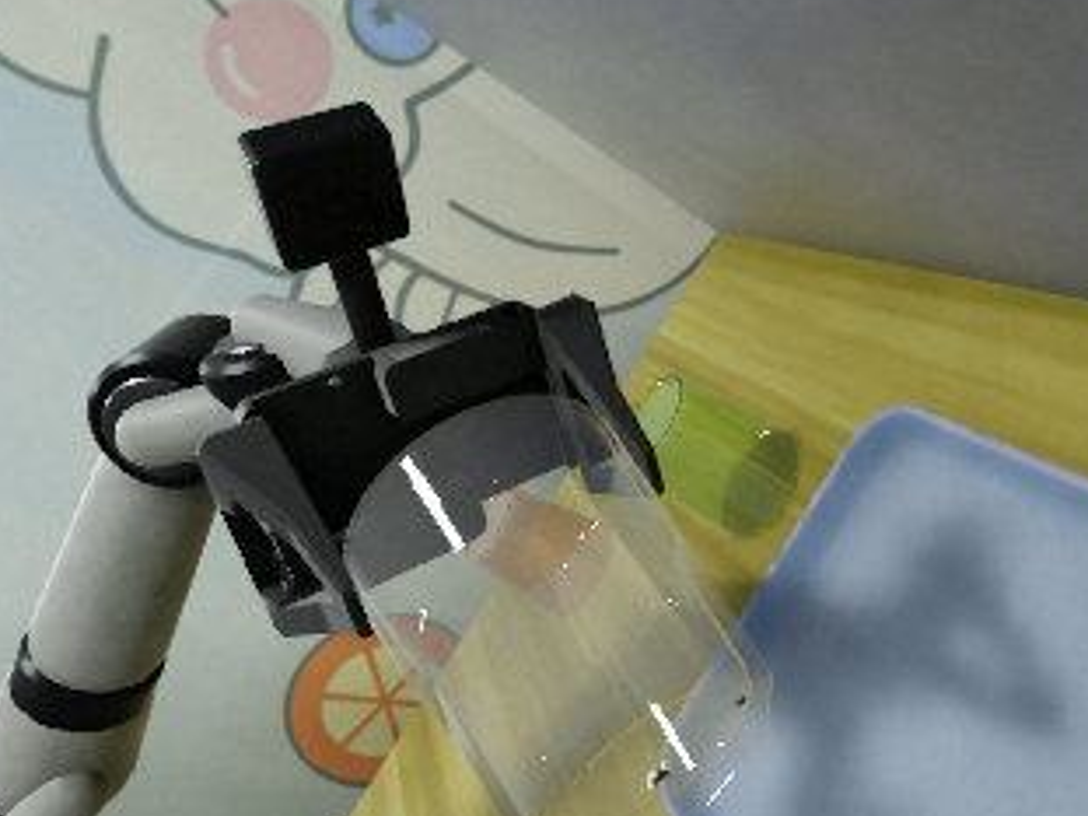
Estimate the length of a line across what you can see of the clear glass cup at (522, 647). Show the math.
Physical size: about 7.1 cm
Endpoints: (430, 709), (685, 540)
Size in the image = sqrt((685 - 430)^2 + (709 - 540)^2) = 306 px
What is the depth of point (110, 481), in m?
0.422
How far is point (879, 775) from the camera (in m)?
0.371
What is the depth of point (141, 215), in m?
0.672
